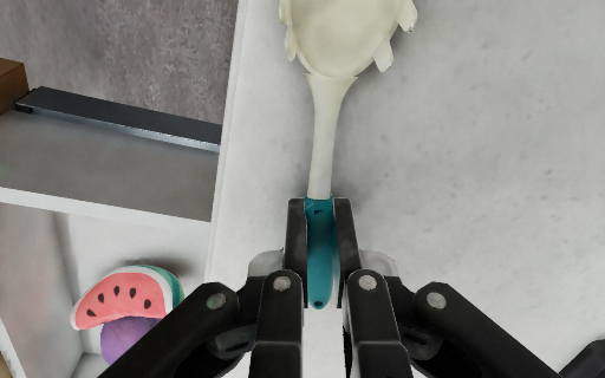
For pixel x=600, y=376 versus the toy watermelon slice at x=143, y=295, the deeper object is the toy watermelon slice at x=143, y=295.
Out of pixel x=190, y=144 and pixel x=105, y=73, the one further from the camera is pixel x=105, y=73.
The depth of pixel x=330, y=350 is 22.1cm.
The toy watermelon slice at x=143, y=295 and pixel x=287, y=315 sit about 31.8cm from each other.
